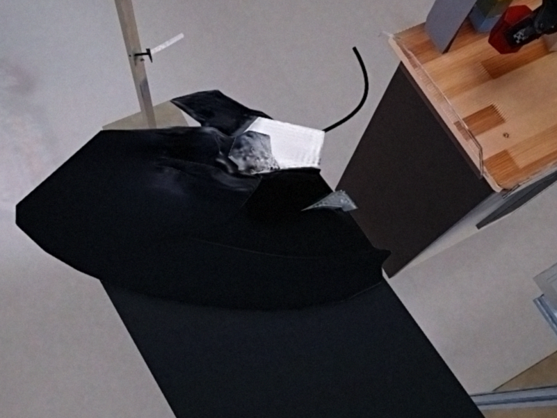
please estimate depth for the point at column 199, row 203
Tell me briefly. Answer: The point at column 199, row 203 has a depth from the camera of 600 mm.
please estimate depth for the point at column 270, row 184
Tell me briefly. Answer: The point at column 270, row 184 has a depth from the camera of 634 mm.
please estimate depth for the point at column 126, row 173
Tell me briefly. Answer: The point at column 126, row 173 has a depth from the camera of 607 mm.
